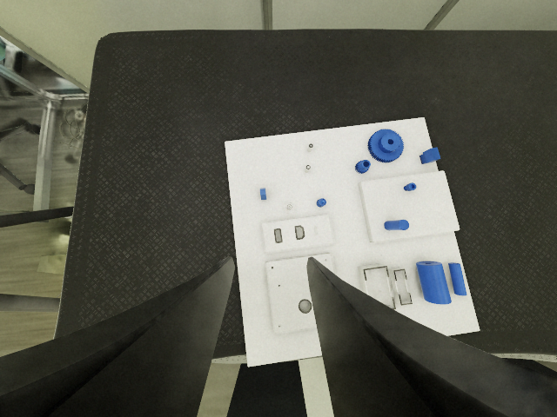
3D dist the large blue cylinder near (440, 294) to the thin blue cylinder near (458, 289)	5.2 cm
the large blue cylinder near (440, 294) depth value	26.5 cm
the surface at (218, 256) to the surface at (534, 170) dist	60.8 cm
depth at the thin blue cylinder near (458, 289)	28.5 cm
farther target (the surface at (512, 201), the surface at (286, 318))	the surface at (512, 201)
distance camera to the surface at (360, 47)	36.3 cm
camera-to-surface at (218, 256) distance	30.6 cm
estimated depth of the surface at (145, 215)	31.4 cm
